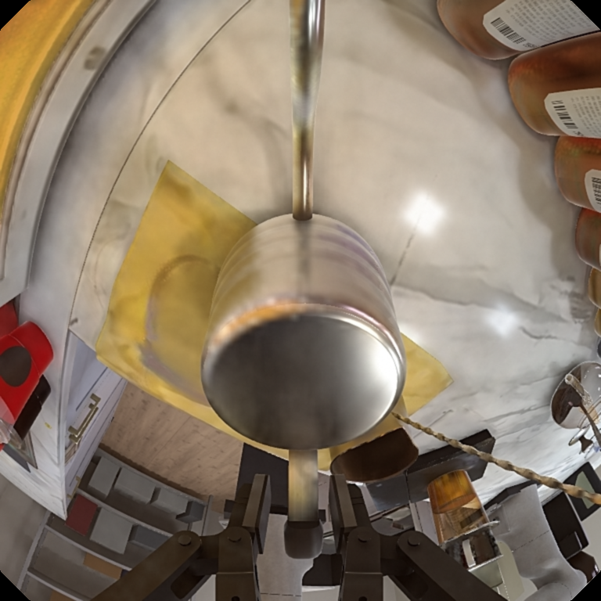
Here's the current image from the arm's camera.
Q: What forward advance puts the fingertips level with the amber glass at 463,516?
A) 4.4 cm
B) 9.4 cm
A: B
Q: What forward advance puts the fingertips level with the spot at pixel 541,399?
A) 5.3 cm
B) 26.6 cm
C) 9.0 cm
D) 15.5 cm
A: D
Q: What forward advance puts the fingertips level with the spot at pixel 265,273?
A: 0.5 cm.
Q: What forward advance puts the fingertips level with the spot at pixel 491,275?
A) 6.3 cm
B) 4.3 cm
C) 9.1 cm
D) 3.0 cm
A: C
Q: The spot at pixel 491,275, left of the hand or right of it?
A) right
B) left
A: A
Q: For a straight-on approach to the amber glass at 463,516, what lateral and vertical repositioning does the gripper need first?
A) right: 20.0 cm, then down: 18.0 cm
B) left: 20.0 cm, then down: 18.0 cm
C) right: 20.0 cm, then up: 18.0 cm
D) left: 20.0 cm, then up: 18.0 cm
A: A
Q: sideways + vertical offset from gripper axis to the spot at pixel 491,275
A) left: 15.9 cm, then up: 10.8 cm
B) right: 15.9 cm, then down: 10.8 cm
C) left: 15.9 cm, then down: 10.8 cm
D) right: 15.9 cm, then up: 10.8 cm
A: D
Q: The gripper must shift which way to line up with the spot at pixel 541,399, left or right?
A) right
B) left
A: A
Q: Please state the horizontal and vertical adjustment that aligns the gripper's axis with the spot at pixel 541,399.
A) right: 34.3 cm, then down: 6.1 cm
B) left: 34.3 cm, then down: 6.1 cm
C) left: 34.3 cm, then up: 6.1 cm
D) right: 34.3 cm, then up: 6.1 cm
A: A
